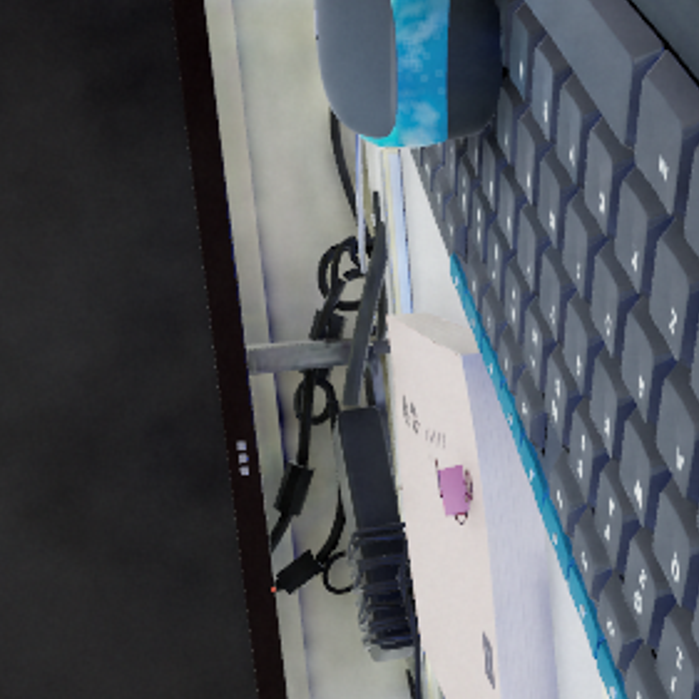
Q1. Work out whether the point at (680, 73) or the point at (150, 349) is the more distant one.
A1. point at (150, 349)

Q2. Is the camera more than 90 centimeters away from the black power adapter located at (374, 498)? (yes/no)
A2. no

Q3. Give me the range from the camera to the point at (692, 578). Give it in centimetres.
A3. 18.6

